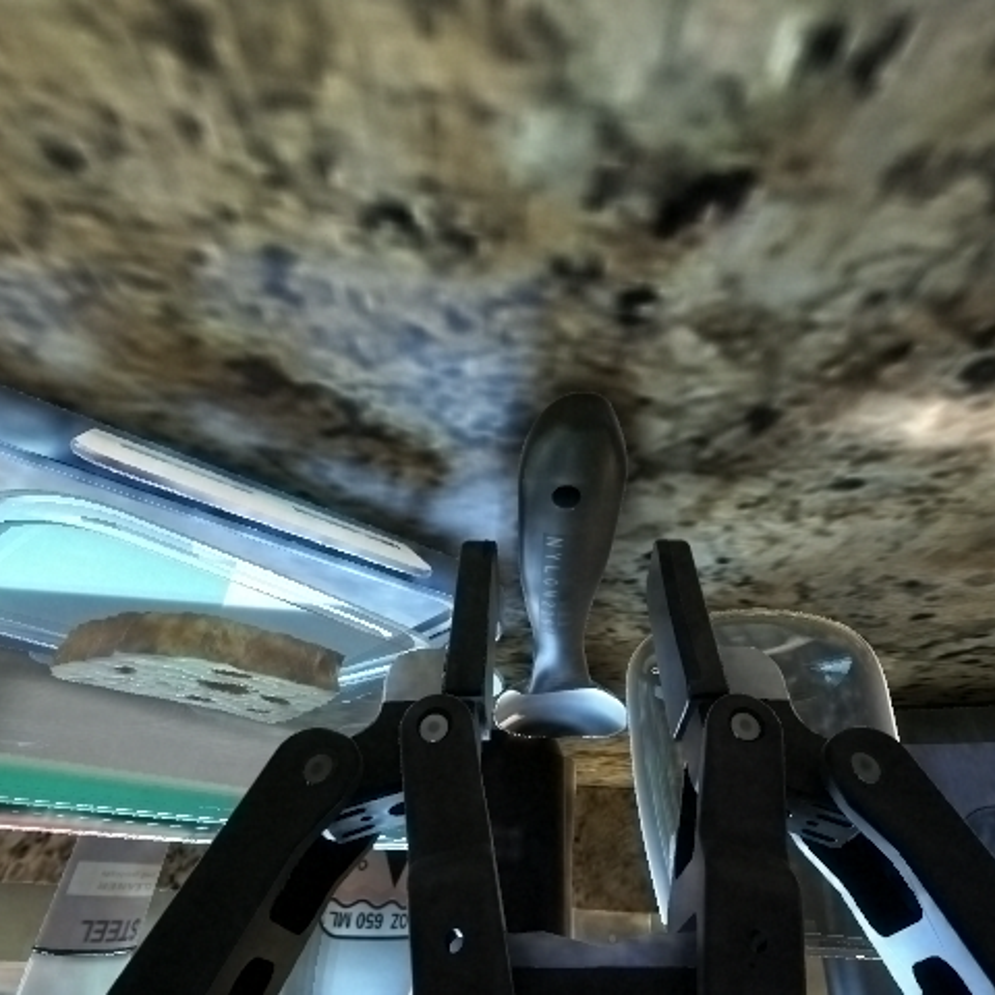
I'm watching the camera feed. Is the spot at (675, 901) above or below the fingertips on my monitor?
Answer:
Below
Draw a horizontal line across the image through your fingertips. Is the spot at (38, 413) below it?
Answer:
No
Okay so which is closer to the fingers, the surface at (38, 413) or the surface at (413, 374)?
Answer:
The surface at (413, 374)
